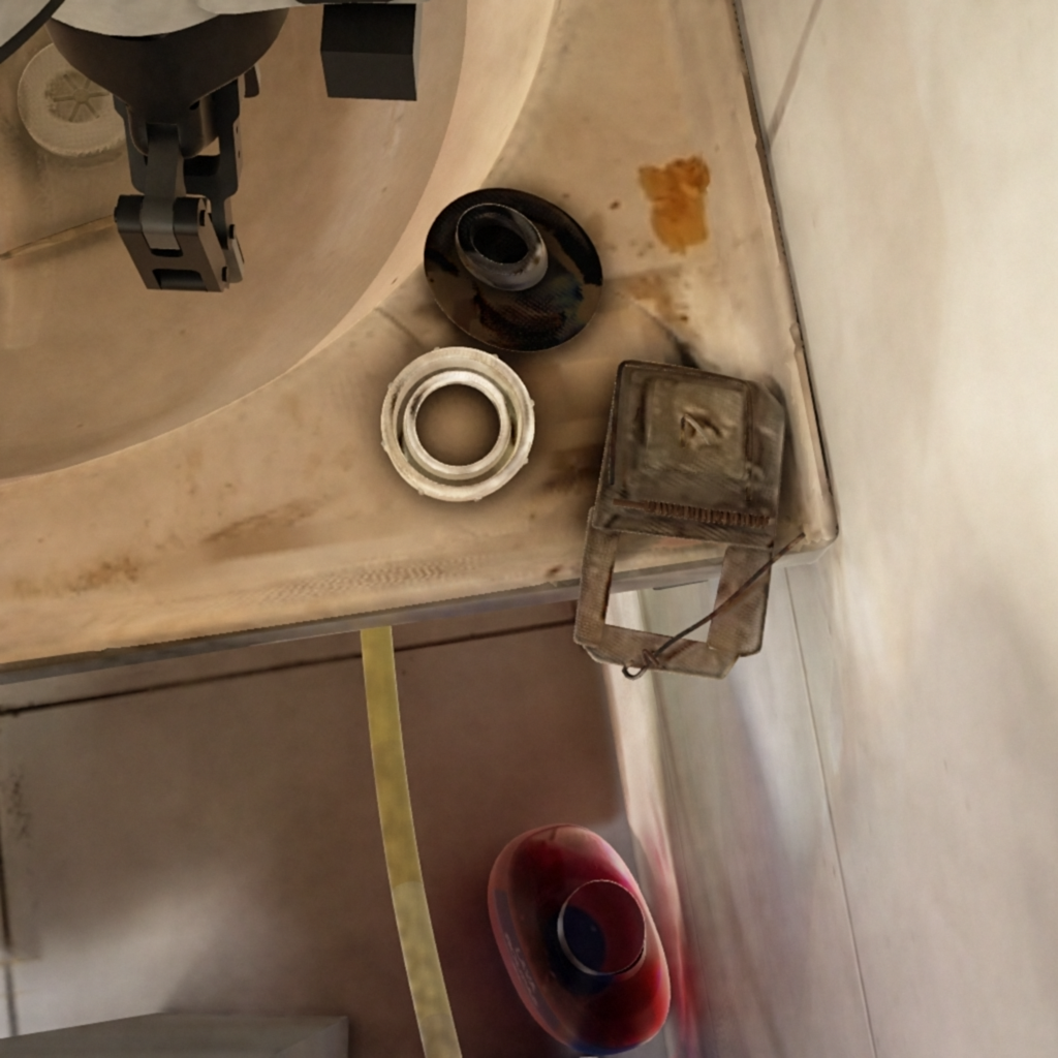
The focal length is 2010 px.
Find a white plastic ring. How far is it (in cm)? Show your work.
Location: (509, 412)
Edge pixels: (403, 478), (511, 369)
Size in pixels = √((511 − 403)² + (478 − 369)²) = 153 px
Real size ≈ 4.9 cm
Depth = focal length × real size / size in pixels = 2010 × 4.9 / 153 = 64.4 cm
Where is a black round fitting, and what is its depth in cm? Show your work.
Location: (514, 246)
Edge pixels: (429, 228), (596, 311)
Size in pixels = √((596 − 429)² + (311 − 228)²) = 186 px
Real size ≈ 6.1 cm
Depth = focal length × real size / size in pixels = 2010 × 6.1 / 186 = 65.9 cm
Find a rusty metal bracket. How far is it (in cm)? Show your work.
Location: (666, 442)
Edge pixels: (668, 672), (726, 375)
Size in pixels = √((726 − 668)² + (672 − 375)²) = 303 px
Real size ≈ 9.7 cm
Depth = focal length × real size / size in pixels = 2010 × 9.7 / 303 = 64.3 cm
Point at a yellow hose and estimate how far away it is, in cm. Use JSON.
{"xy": [386, 752], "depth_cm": 108.5}
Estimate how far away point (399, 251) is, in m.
0.779
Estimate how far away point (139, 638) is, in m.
0.621
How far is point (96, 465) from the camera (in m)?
0.649
